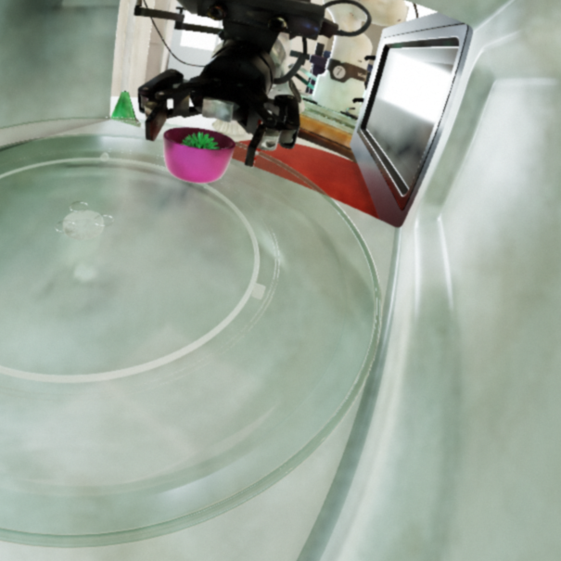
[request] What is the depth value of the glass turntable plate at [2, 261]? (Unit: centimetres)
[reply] 13.4 centimetres or so.
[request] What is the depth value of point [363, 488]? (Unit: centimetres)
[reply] 10.4 centimetres or so.
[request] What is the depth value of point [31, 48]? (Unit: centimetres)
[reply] 21.2 centimetres or so.
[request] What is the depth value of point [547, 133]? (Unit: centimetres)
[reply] 10.0 centimetres or so.
